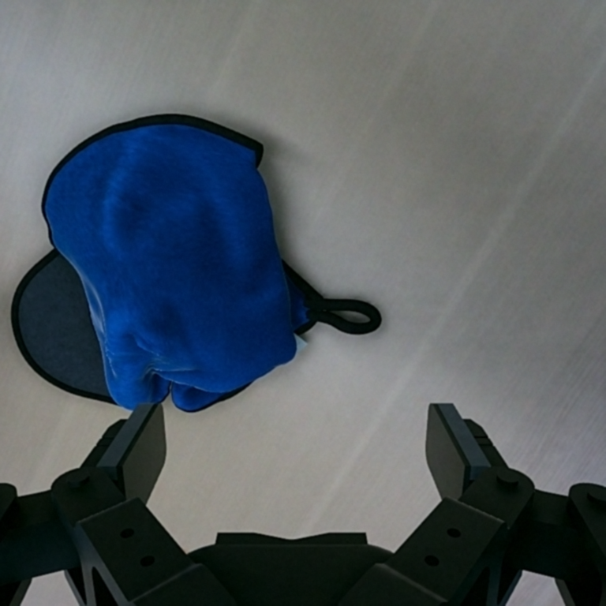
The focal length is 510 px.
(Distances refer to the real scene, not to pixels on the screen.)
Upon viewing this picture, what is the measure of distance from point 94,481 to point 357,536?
62mm

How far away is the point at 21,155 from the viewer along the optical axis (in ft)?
0.963

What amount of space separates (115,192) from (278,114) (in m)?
0.101

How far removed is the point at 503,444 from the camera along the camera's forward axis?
346 mm

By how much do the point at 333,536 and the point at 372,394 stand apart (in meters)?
0.235

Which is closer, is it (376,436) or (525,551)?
(525,551)

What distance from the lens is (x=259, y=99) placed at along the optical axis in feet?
0.936

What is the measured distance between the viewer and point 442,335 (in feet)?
1.064

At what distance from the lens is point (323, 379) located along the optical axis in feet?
1.091

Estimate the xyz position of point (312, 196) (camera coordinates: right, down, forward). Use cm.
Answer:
(0.5, -6.3, 30.0)

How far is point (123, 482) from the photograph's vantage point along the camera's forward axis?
12.8 cm

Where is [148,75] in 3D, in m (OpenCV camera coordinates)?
(-0.086, -0.127, 0.282)

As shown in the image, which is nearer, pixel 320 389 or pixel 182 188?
pixel 182 188

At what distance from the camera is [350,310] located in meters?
0.312

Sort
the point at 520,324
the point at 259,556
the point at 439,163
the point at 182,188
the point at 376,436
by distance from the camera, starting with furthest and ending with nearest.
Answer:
the point at 376,436 > the point at 520,324 > the point at 439,163 > the point at 182,188 > the point at 259,556

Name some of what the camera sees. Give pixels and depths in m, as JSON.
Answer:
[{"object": "blue oven mitt", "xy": [151, 314], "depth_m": 0.245}]

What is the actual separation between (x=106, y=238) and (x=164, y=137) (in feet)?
0.194

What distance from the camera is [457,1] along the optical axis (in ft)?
0.891
